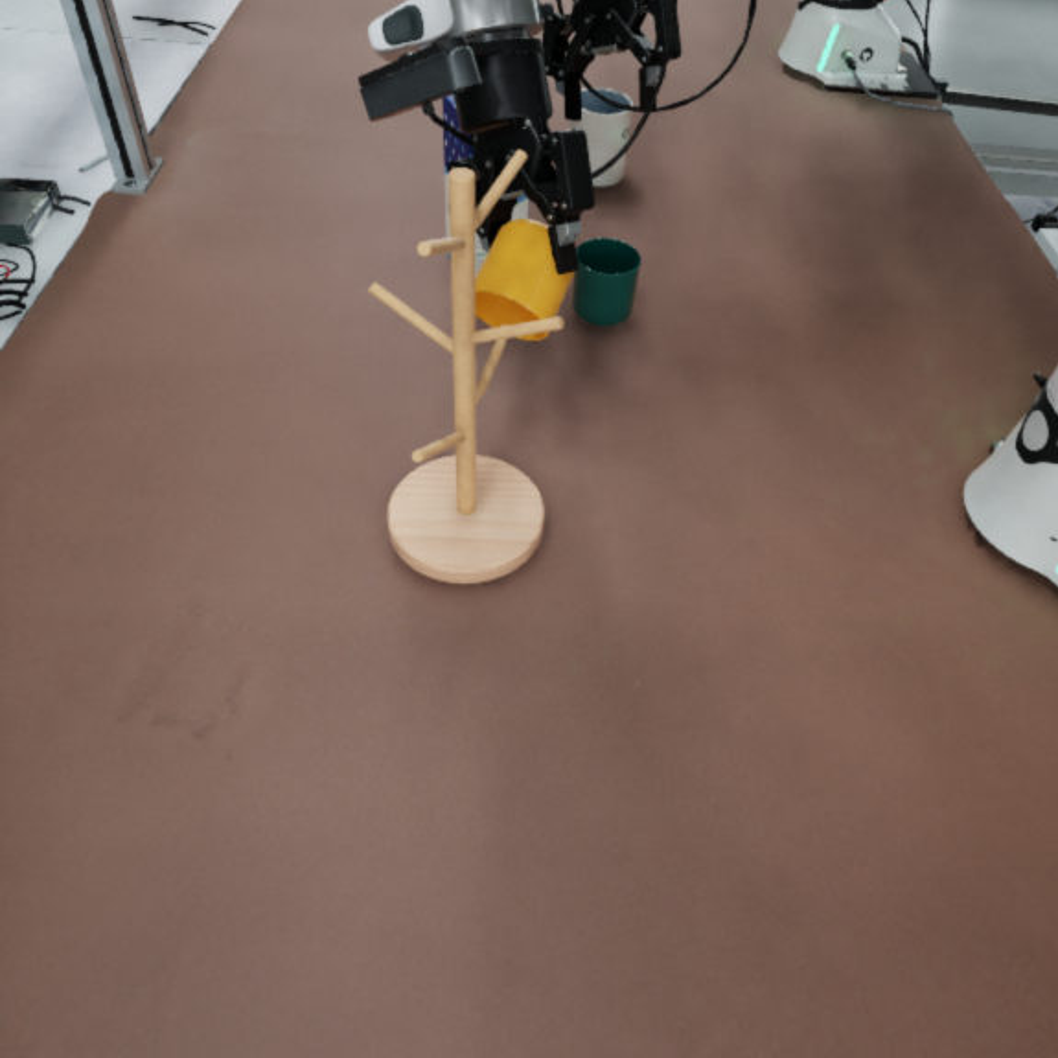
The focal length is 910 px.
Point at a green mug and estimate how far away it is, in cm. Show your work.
Location: (602, 286)
Endpoints: (600, 327), (610, 239)
Apparent size = sqrt((610 - 600)^2 + (327 - 239)^2) = 89 px
Actual size: about 10.0 cm
Depth = focal length * actual size / apparent size = 910 * 10.0 / 89 = 102.2 cm
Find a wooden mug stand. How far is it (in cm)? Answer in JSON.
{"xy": [435, 523], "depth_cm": 77.1}
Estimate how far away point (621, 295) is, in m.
0.984
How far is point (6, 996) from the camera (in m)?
0.525
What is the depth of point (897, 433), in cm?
93.6
